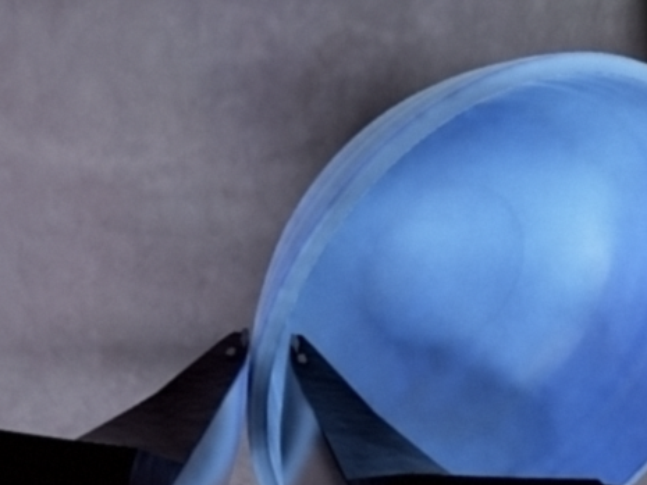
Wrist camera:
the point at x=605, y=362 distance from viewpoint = 18.7cm.
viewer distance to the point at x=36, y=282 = 15.9cm.
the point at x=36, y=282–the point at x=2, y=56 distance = 6.0cm.
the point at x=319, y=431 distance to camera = 9.2cm.
